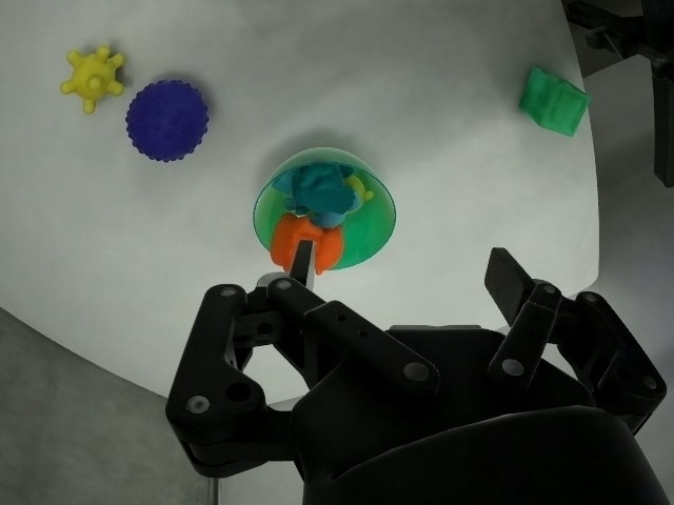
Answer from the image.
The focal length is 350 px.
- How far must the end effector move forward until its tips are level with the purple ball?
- 13.4 cm
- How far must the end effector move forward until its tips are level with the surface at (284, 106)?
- 22.5 cm
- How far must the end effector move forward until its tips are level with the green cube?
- 19.9 cm
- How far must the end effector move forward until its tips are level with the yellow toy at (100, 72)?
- 14.4 cm
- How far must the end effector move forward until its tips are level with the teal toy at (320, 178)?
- 15.2 cm
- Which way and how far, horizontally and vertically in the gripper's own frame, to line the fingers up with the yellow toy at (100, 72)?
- left 26.3 cm / up 11.9 cm
